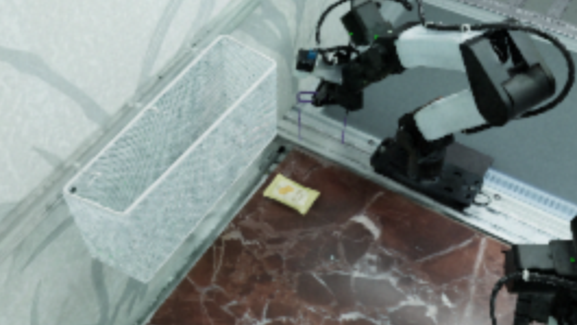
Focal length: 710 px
Operator: Would you say the yellow snack packet at pixel (290,193) is behind the white wire mesh basket at pixel (107,219), depth-wise, from the camera's view?
Options: No | Yes
Robot: Yes
Operator: Check which of the surface at (445,31) and the surface at (251,267) is farther from the camera.
Options: the surface at (445,31) | the surface at (251,267)
Robot: the surface at (251,267)
Operator: Has the surface at (423,121) got more than 2.3 m of space between it and the camera?
Options: Yes | No
Robot: No
